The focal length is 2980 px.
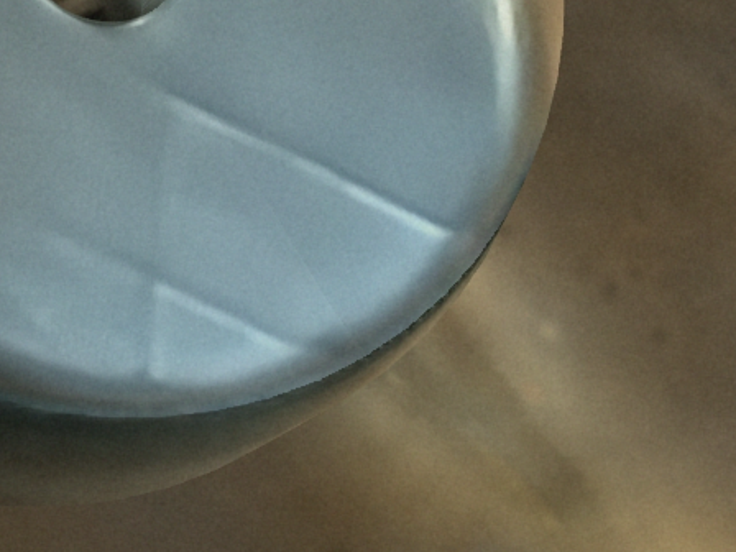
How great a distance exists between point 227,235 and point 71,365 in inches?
2.33

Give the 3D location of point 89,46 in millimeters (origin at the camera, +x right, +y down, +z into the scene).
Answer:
(-76, -63, 817)

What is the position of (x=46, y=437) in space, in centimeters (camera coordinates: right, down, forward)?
(-8.6, 4.3, 79.8)

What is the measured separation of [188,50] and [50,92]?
43mm

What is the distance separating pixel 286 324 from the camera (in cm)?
81.6

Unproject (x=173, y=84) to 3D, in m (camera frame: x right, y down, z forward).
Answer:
(-0.054, -0.053, 0.823)

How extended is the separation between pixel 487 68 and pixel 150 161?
0.107 m

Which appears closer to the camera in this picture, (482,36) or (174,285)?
(174,285)

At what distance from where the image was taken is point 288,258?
32.33 inches

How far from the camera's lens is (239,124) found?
2.712ft

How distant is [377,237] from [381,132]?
31mm

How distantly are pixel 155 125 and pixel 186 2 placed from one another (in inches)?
1.50

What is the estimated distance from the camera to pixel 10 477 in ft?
2.737

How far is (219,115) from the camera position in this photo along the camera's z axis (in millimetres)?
825

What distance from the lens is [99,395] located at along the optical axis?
789 mm

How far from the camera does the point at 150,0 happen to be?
0.867 meters

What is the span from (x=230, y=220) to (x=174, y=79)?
4.2 cm

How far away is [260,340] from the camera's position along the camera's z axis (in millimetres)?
812

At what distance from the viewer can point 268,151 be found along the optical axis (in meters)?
0.828
